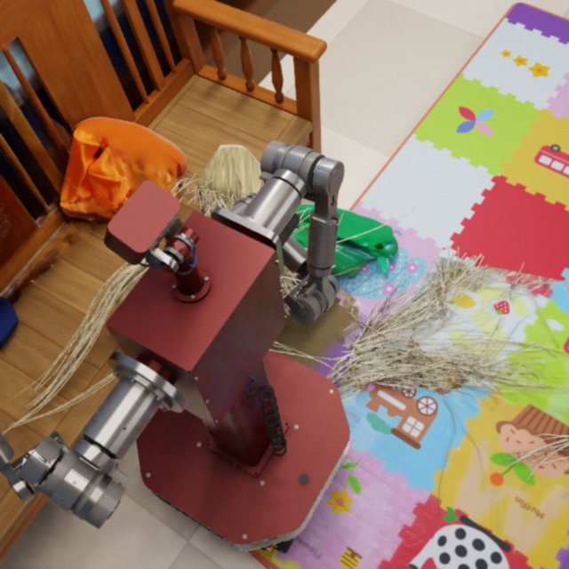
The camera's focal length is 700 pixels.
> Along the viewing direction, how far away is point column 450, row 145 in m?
Approx. 2.79 meters.
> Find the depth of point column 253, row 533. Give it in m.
Approx. 1.79 meters.
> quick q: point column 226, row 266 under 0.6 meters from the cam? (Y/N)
N.
